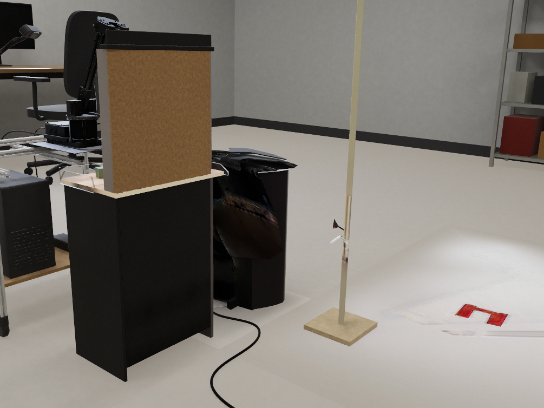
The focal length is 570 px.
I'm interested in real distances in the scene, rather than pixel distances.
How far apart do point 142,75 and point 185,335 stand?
787 millimetres

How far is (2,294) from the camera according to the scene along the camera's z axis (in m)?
1.783

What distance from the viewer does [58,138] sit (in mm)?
1839

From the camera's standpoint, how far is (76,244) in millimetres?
1618

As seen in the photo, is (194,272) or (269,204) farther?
(269,204)

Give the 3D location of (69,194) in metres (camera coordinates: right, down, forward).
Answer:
(-0.560, -0.026, 1.590)

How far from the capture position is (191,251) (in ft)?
5.600

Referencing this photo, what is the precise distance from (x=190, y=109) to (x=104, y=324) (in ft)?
2.127

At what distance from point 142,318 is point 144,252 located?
0.190m

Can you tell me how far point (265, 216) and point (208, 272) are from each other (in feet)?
0.906

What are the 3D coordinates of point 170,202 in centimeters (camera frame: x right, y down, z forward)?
(-28.4, -0.5, 160.4)

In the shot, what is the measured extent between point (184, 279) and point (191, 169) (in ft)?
1.083

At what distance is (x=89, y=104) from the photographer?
1822 millimetres

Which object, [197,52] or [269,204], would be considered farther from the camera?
[269,204]

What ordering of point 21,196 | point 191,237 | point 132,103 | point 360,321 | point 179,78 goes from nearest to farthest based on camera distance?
point 132,103 < point 179,78 < point 191,237 < point 21,196 < point 360,321

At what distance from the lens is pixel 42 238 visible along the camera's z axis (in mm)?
1894

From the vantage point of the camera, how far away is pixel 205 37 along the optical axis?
1.595m

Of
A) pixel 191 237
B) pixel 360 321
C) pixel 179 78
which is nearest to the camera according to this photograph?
pixel 179 78

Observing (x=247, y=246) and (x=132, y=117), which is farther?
(x=247, y=246)

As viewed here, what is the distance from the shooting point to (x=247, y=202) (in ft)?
6.312

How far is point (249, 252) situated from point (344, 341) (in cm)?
43.8

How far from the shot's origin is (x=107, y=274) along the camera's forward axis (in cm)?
154.5

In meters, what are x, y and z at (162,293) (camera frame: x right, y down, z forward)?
(-0.314, 0.254, 1.642)
